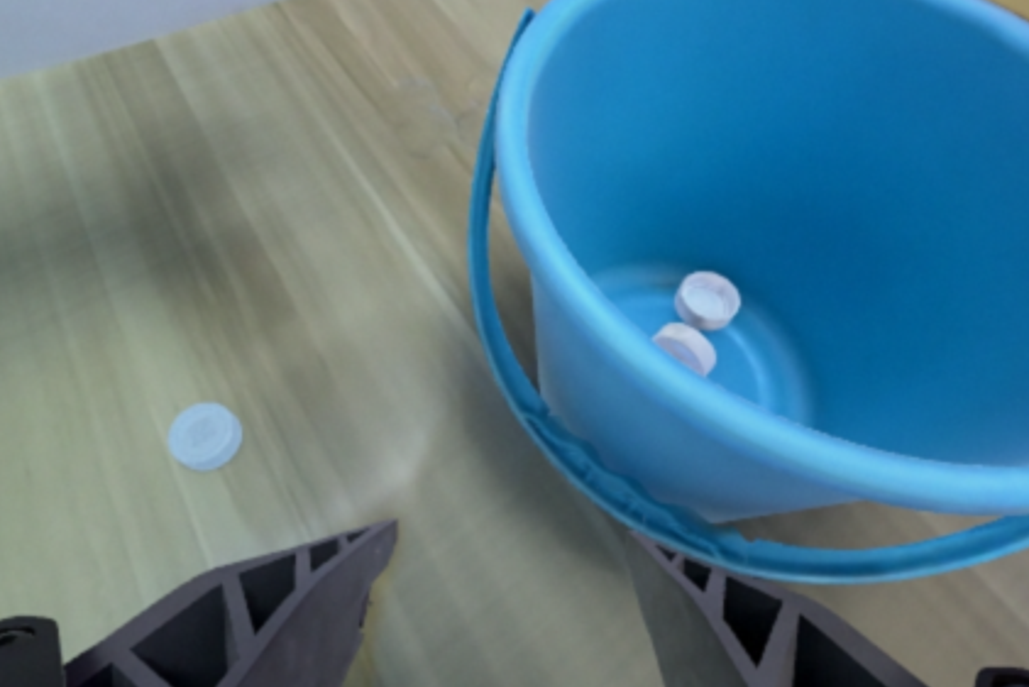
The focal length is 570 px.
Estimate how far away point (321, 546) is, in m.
0.09
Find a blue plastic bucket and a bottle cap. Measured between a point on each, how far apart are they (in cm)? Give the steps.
Blue plastic bucket: at (861, 140), depth ≈ 25.3 cm
Bottle cap: at (201, 426), depth ≈ 28.7 cm
Difference across the image ≈ 33.8 cm
Depth difference = 28.7 − 25.3 = 3.4 cm
Distance = √(difference across the image² + depth difference²) = √(33.8² + 3.4²) = 34.0 cm
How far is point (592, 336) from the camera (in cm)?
13.7
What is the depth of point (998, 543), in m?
0.17
